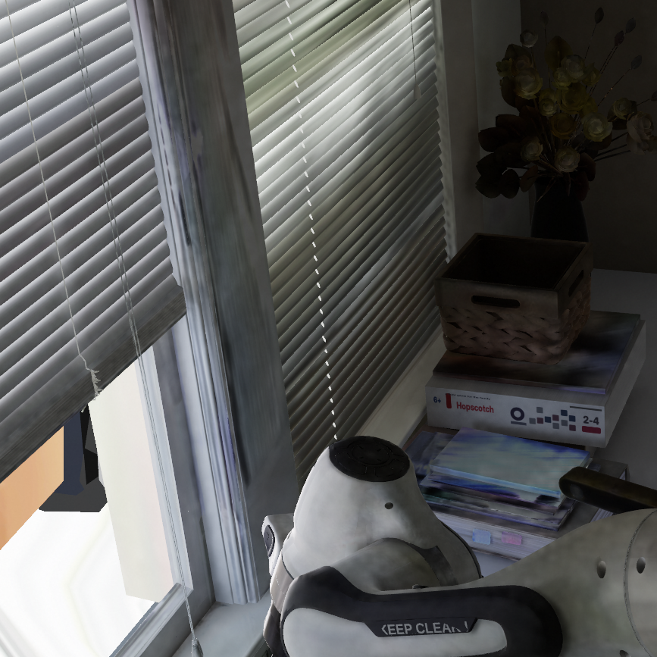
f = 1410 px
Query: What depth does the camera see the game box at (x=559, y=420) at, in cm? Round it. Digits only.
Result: 194
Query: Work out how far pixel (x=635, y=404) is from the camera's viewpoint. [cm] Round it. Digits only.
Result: 213
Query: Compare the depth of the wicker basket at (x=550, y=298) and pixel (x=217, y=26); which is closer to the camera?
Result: pixel (x=217, y=26)
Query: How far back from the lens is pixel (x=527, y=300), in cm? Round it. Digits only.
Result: 196
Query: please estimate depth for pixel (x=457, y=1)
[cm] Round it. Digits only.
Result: 209
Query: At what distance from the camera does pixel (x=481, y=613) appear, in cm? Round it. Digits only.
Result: 99
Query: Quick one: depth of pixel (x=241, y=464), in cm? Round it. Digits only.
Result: 160
